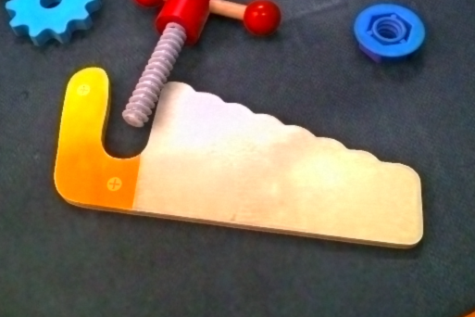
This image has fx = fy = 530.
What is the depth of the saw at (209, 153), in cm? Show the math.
True span ≈ 16.8 cm
Endpoints: (59, 133), (420, 181)
Span in the image = √((420 - 59)² + (181 - 133)²) = 364 px
Depth = focal length × true span / span in the image = 530 × 16.8 / 364 = 24.5 cm
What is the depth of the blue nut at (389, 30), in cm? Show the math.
True span ≈ 3.1 cm
Endpoints: (366, 53), (410, 10)
Span in the image = √((410 - 366)² + (53 - 10)²) = 62 px
Depth = focal length × true span / span in the image = 530 × 3.1 / 62 = 26.5 cm
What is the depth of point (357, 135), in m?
0.254
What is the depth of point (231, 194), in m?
0.236
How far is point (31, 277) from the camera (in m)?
0.231
